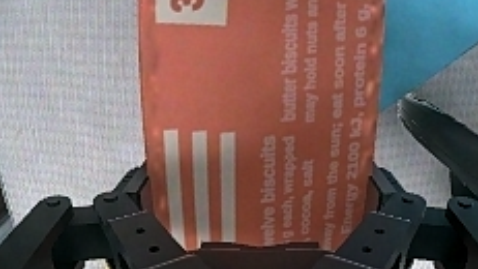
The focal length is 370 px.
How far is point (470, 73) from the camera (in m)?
0.311
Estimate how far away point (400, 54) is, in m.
0.195
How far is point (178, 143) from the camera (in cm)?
12.6
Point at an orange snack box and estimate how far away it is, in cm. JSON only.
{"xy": [226, 5], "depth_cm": 11.6}
